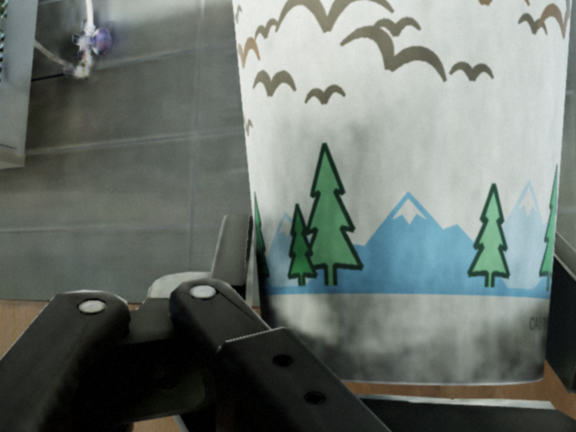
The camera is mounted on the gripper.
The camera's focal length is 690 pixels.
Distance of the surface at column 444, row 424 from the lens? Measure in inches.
3.8 inches

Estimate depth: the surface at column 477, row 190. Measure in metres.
0.124 metres

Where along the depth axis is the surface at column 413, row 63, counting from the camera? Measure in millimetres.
124 millimetres

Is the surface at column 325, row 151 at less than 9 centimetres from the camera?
nope

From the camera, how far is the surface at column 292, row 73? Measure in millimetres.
134 millimetres

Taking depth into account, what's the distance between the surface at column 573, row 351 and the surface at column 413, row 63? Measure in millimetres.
66 millimetres

